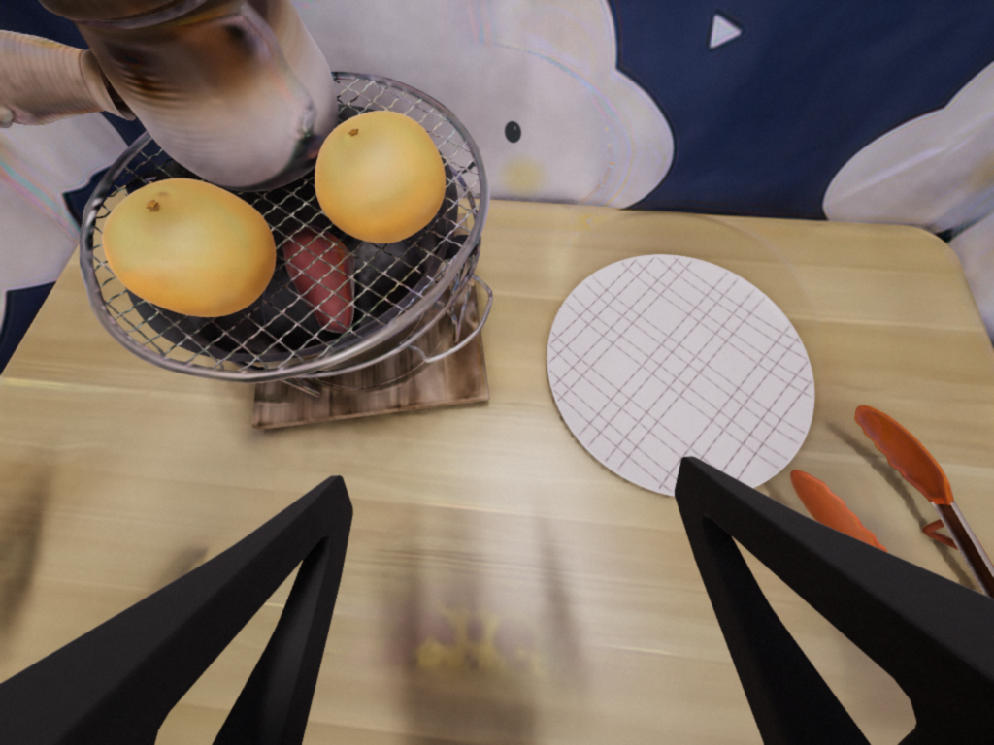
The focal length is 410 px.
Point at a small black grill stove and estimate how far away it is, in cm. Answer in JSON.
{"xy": [393, 343], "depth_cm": 34.0}
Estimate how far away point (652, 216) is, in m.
0.48
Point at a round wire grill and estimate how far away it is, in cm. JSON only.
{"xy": [333, 356], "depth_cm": 21.4}
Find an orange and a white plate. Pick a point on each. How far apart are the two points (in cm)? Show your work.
Orange: at (176, 227), depth ≈ 18.9 cm
White plate: at (632, 338), depth ≈ 41.4 cm
Gap in the image plane ≈ 28.9 cm
Depth gap = 41.4 − 18.9 = 22.5 cm
Total distance = √(gap in the image plane² + depth gap²) = √(28.9² + 22.5²) = 36.6 cm
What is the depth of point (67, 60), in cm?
21.1
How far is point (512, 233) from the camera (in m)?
0.47
